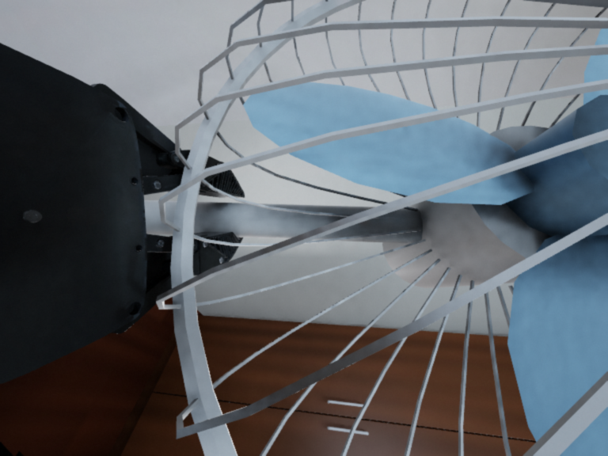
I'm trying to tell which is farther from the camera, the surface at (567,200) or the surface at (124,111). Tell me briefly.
That would be the surface at (567,200).
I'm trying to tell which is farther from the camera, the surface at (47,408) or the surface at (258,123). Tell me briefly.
That would be the surface at (47,408).
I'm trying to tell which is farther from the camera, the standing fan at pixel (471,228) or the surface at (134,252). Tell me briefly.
That would be the standing fan at pixel (471,228).
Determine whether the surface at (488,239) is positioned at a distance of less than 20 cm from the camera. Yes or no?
yes
